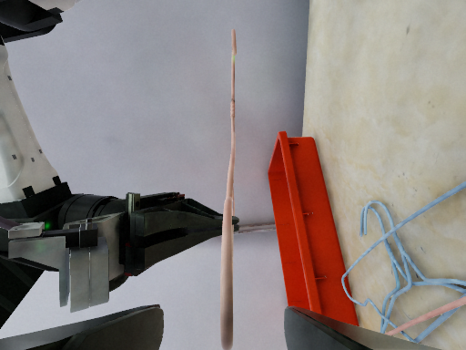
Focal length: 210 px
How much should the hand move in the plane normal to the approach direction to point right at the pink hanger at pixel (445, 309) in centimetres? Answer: right 17.8 centimeters, down 8.0 centimeters
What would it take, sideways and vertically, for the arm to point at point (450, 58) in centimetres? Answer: right 17.7 centimeters, up 11.4 centimeters
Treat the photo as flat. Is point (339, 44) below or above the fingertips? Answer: above
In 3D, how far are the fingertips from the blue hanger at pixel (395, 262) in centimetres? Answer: about 25.2 centimeters
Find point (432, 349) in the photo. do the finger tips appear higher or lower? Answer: higher
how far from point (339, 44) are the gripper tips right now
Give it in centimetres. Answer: about 38.9 centimeters
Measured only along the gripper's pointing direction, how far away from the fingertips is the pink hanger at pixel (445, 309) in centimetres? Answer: about 6.2 centimeters
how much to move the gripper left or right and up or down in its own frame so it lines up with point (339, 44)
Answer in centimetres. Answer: right 17.0 centimeters, up 17.3 centimeters
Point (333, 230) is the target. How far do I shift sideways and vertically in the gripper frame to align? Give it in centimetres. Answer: right 19.9 centimeters, down 14.7 centimeters
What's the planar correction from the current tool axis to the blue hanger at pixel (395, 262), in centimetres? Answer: right 19.2 centimeters, down 9.4 centimeters
